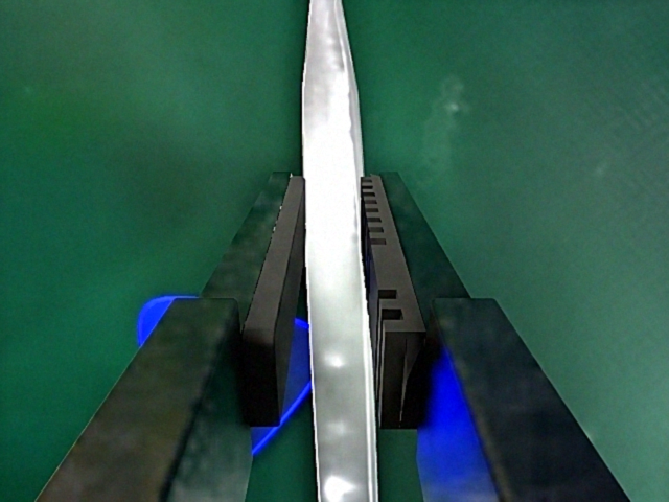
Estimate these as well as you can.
Input: Would you say point x=201, y=295 or point x=308, y=33 is farther from the camera?
Output: point x=308, y=33
Input: Judging from the image, how far is point x=340, y=351 from point x=351, y=417 (millimetres)?
Output: 12
Input: For this photo, is point x=223, y=268 or point x=329, y=360 closer to the camera?
Output: point x=223, y=268
Input: Does point x=324, y=94 fall at a range of less than 50 millimetres from the camera? (Y/N)
Output: N
Input: what is distance of point x=351, y=417 to the camera
(Unit: millimetres)
Output: 88
